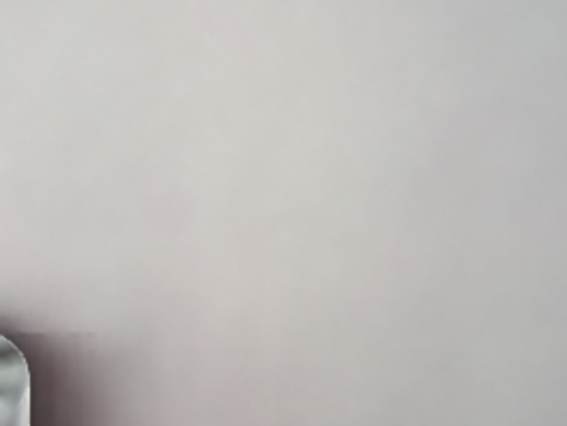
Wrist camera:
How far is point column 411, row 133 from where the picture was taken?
Roughly 95mm.
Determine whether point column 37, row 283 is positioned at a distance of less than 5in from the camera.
yes
